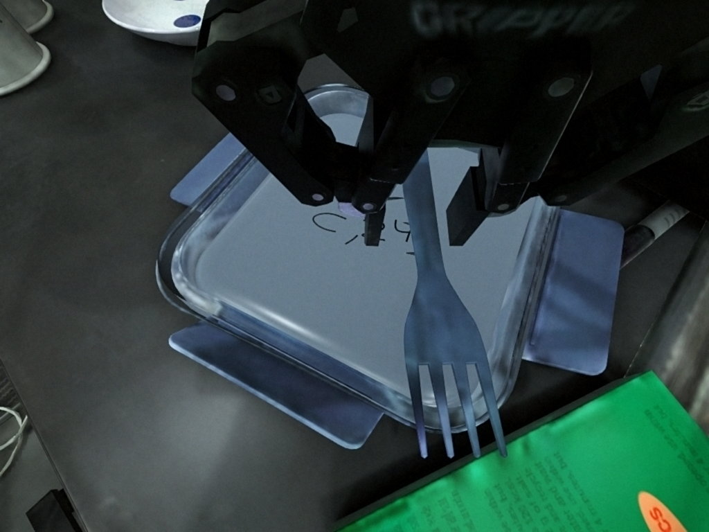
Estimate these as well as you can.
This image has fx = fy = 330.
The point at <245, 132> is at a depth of 8.8 centimetres.
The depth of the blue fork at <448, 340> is 13.0 centimetres.
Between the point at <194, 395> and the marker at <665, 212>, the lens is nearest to the point at <194, 395>.
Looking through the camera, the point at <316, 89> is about 21.4 centimetres away.
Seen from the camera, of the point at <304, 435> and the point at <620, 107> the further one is the point at <304, 435>.
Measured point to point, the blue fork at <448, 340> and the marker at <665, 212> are 14.2 centimetres apart.
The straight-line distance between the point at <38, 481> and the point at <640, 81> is 132.6 centimetres.
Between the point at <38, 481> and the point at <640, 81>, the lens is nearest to the point at <640, 81>.
